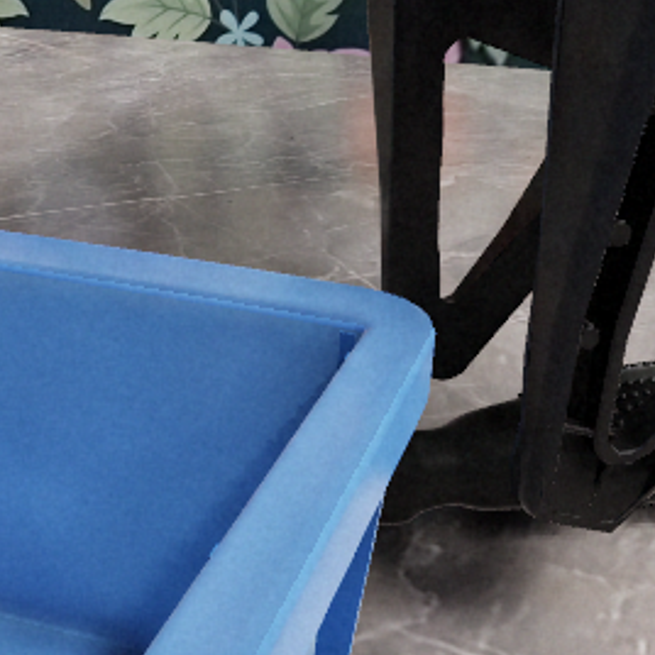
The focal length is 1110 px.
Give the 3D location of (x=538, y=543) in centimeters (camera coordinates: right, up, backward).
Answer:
(3.7, -3.8, -19.7)

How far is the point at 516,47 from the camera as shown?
194 mm

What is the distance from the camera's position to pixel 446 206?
39.0 cm

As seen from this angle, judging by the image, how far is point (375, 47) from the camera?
19.7cm

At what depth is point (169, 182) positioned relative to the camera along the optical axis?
15.82 inches

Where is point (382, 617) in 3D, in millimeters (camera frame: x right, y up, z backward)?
(9, -46, -174)

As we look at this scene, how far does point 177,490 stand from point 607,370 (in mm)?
58

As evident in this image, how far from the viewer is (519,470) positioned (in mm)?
157

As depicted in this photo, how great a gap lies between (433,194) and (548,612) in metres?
0.074

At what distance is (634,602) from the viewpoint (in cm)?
18.2

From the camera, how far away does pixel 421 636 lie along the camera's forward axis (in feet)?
0.558

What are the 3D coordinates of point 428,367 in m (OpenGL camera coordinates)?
(0.011, -0.005, -0.125)

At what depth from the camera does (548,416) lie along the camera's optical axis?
0.149m

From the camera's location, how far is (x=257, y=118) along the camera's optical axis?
50.5cm

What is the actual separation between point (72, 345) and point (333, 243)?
0.213 meters
